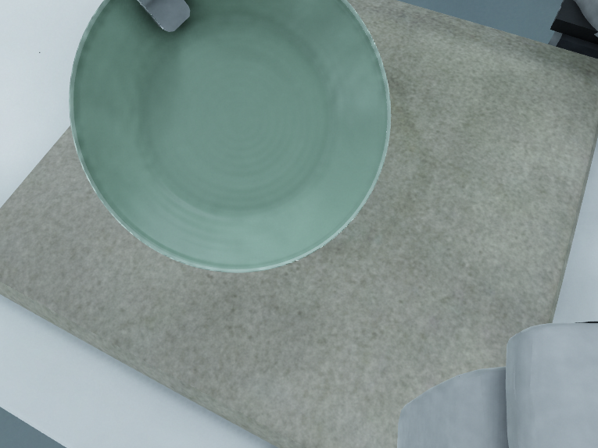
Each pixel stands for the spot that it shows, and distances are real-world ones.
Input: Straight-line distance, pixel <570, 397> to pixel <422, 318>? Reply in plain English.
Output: Measured point to point, pixel <570, 397> and pixel <422, 318> are 24.8 cm apart.
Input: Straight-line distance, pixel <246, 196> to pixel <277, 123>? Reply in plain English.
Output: Measured point to point, pixel <246, 196> and pixel <277, 123> are 4.8 cm apart.
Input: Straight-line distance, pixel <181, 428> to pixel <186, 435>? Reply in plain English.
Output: Measured point to point, pixel <181, 428> and pixel <186, 435> are 0.6 cm apart.
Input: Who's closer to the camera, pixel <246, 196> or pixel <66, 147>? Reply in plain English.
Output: Between pixel <246, 196> and pixel <66, 147>, the one closer to the camera is pixel <246, 196>.
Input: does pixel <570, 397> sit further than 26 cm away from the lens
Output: no
